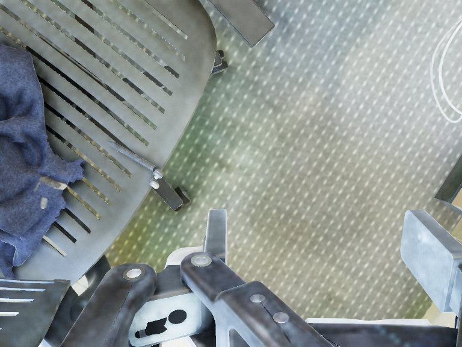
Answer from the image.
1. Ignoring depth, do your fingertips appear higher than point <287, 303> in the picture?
yes
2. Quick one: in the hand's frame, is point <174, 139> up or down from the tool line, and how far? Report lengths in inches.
2.6 in down
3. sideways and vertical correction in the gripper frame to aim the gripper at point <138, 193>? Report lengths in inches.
6.5 in to the left, 5.5 in down
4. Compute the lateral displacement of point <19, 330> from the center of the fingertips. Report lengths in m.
0.232 m to the left
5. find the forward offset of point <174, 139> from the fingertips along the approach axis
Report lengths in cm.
39.5 cm
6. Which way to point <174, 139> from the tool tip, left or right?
left
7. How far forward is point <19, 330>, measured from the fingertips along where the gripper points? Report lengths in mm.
157 mm
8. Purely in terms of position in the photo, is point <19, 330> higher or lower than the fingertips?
lower
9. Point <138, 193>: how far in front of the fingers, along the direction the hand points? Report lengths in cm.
38.2 cm
